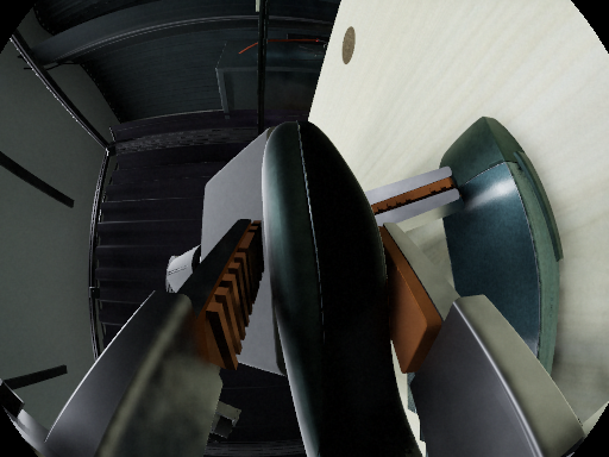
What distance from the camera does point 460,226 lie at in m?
0.085

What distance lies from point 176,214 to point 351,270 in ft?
5.880

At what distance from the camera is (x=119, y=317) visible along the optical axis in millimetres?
1318

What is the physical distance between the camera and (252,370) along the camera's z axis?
4.781 ft

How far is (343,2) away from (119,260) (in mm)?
1927

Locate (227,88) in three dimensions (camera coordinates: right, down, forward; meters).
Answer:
(-0.527, -0.961, 1.414)

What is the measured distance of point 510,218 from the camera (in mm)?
59

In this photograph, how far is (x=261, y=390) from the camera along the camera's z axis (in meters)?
1.459

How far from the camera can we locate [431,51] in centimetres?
10.2

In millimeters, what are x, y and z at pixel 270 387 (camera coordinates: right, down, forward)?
(-243, 1140, 1466)

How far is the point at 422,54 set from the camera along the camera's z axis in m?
0.109

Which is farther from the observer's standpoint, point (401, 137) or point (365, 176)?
point (365, 176)

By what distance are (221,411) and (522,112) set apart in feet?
1.737

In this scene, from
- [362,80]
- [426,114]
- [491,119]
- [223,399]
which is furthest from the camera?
[223,399]

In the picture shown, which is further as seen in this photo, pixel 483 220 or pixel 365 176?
pixel 365 176

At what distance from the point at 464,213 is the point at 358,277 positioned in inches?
2.69

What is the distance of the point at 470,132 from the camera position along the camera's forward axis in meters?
0.080
